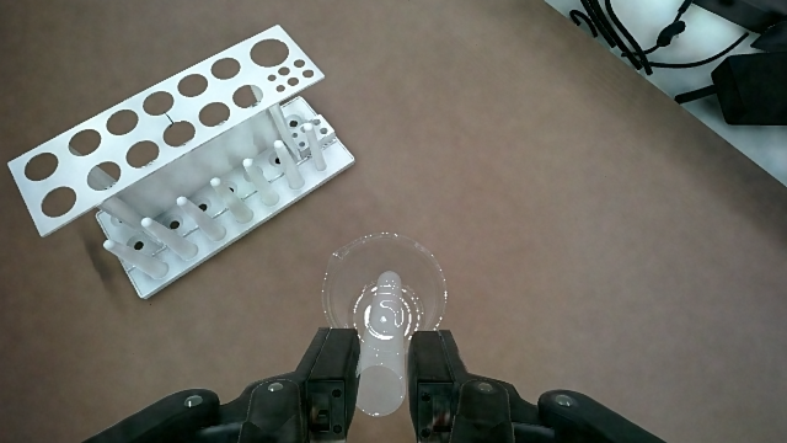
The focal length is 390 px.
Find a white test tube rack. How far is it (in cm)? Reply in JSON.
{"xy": [201, 235], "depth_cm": 35.9}
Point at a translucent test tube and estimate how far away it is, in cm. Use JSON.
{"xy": [383, 363], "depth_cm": 12.8}
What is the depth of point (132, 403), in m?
0.310
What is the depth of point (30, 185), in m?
0.275
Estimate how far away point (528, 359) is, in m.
0.323
